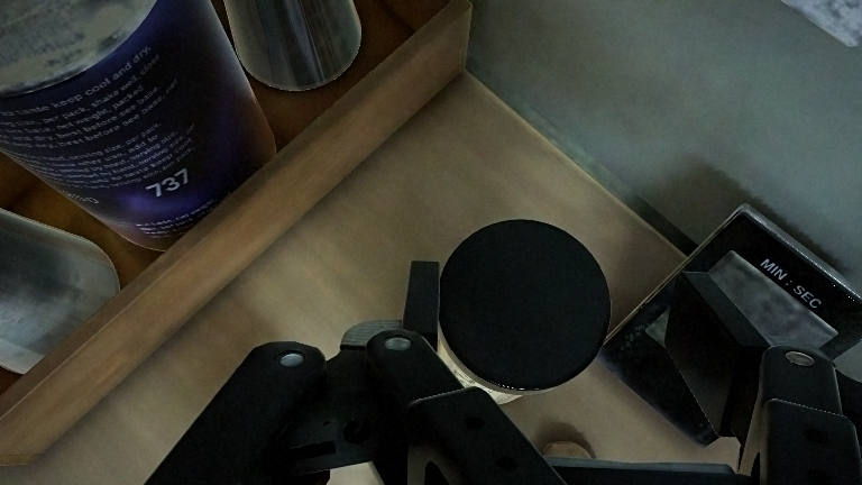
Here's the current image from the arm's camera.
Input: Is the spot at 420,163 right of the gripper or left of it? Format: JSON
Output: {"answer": "left"}
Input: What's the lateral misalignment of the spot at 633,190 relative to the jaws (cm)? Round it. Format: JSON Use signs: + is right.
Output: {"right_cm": 6}
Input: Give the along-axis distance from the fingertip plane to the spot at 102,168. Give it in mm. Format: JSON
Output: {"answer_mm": 45}
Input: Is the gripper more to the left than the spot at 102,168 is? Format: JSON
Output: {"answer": false}
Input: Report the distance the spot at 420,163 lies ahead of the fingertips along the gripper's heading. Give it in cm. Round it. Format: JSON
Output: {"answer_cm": 16}
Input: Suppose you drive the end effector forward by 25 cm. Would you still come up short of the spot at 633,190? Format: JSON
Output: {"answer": false}
